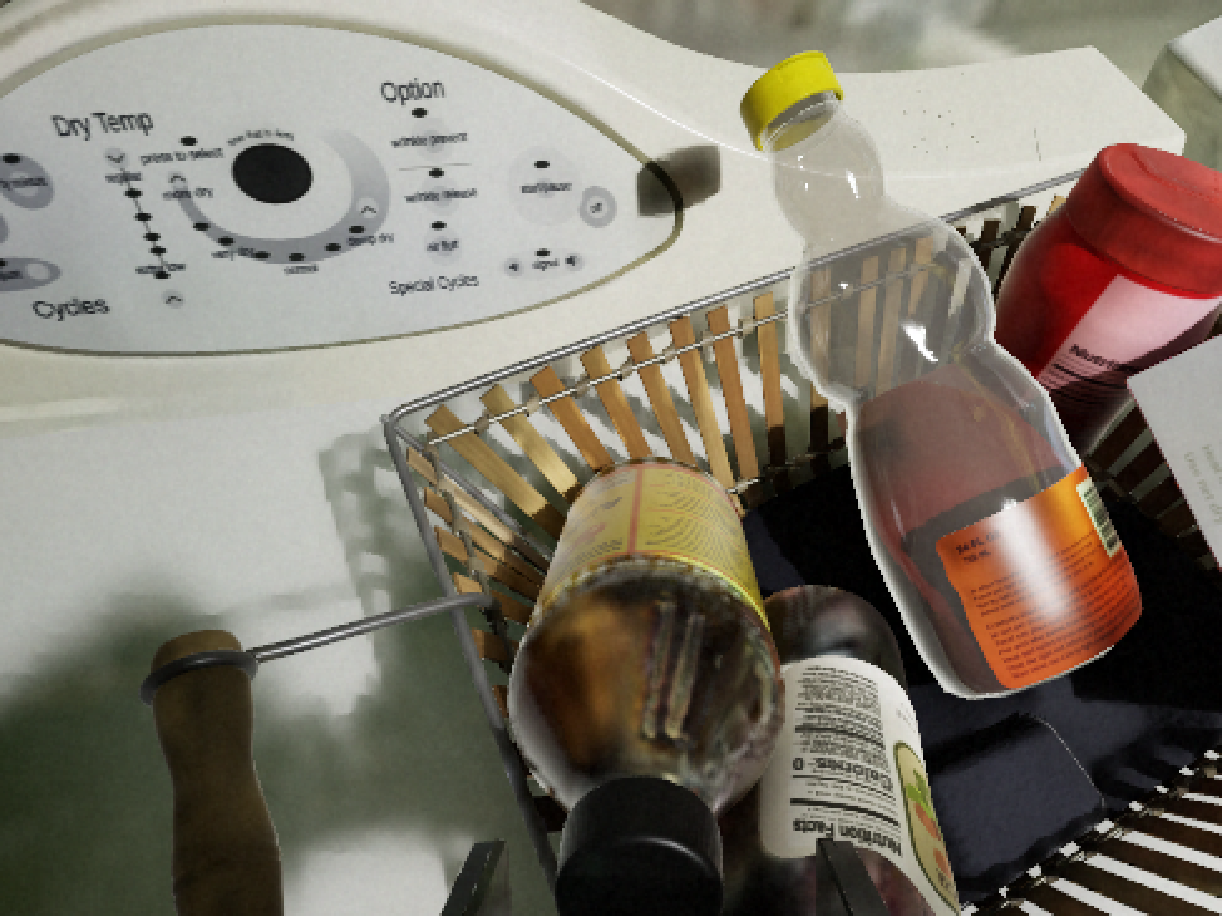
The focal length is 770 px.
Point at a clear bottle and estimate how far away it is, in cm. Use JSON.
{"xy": [919, 367], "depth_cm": 25.7}
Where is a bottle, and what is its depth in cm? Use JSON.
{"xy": [666, 575], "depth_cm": 18.5}
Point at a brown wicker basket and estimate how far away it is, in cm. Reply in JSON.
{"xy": [214, 894], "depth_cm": 14.8}
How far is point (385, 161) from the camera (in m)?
0.337
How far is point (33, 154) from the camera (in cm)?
31.8
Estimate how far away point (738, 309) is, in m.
0.396
